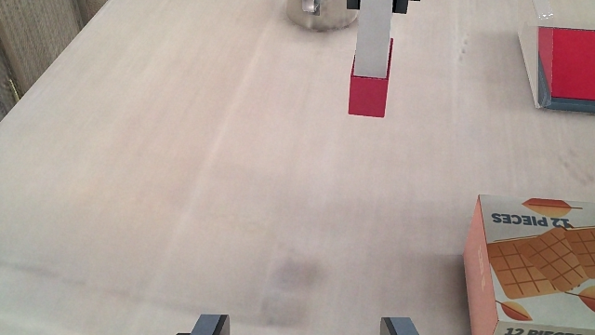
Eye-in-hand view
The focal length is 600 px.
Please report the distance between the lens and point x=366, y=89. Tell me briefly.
From where the picture was taken, point x=366, y=89 is about 28.3 cm away.
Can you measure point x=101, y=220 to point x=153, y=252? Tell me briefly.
distance from point x=101, y=220 to point x=153, y=252 is roughly 4.9 cm
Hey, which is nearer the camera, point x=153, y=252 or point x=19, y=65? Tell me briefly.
Between point x=153, y=252 and point x=19, y=65, the one closer to the camera is point x=153, y=252.
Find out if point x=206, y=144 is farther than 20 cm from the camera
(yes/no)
yes
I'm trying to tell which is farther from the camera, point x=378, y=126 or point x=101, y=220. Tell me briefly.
Between point x=101, y=220 and point x=378, y=126, the one that lies farther from the camera is point x=378, y=126.
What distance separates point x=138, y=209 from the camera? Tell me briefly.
Along the camera's viewing axis, point x=138, y=209 is 41.3 cm out.
